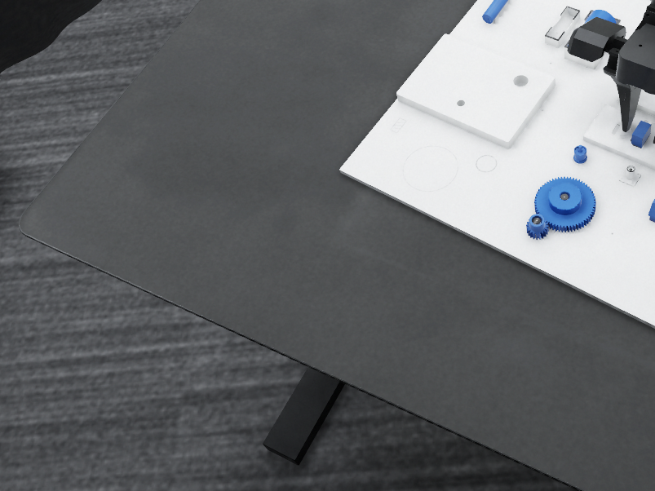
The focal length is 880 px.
the large blue gear at x=585, y=201 breadth (millimeters) = 62
the large blue gear at x=585, y=201 depth estimate (millimeters) = 896
